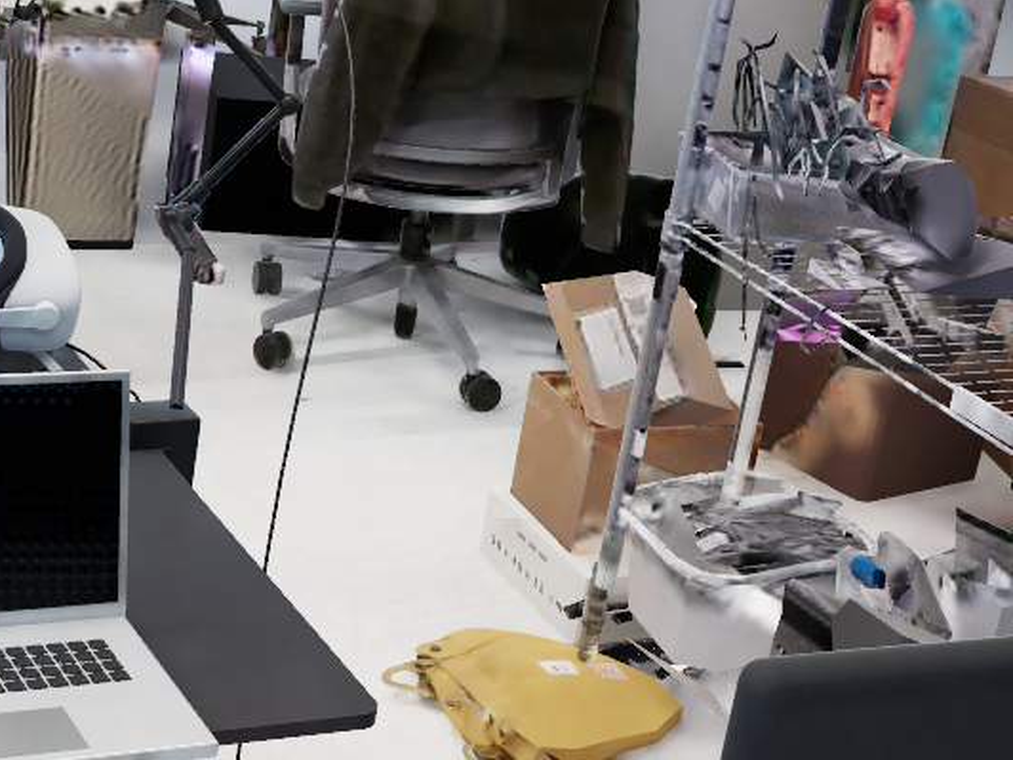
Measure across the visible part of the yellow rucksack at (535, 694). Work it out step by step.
Real size ≈ 36.6 cm
Endpoints: (421, 694), (669, 694)
Apparent size = 669 − 421 = 248 px
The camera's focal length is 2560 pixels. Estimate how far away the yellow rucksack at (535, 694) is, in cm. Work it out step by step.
Depth = focal length × real size / apparent size = 2560 × 36.6 / 248 = 377.8 cm
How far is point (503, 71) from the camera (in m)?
4.443
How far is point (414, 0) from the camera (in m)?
4.358
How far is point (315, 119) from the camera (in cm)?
448.9
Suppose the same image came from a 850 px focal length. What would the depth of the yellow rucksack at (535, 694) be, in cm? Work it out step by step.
Depth = focal length × real size / apparent size = 850 × 36.6 / 248 = 125.4 cm
